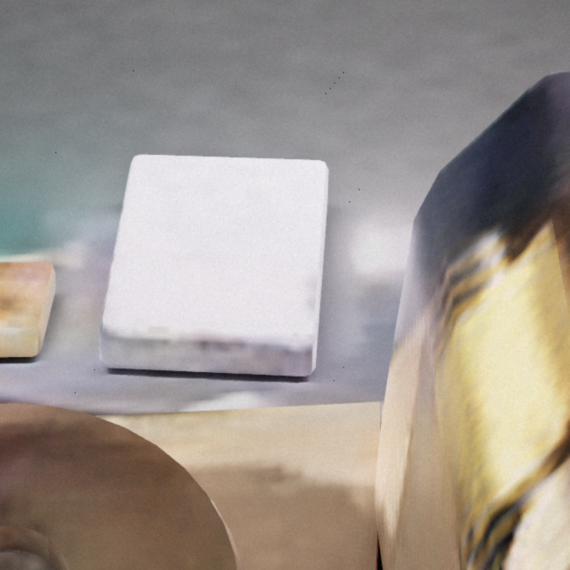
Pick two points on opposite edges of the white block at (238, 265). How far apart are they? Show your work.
True size ≈ 4.2 cm
Edge pixels: (111, 259), (322, 269)
Size in the image = √((322 - 111)² + (269 - 259)²) = 211 px
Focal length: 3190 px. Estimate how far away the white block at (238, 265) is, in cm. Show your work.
Depth = focal length · true size / size in the image = 3190 · 4.2 / 211 = 63.5 cm
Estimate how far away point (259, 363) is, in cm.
61.7
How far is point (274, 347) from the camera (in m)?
0.615
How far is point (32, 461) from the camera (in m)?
0.517
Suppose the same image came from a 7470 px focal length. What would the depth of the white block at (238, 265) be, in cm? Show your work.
Depth = focal length · true size / size in the image = 7470 · 4.2 / 211 = 148.7 cm
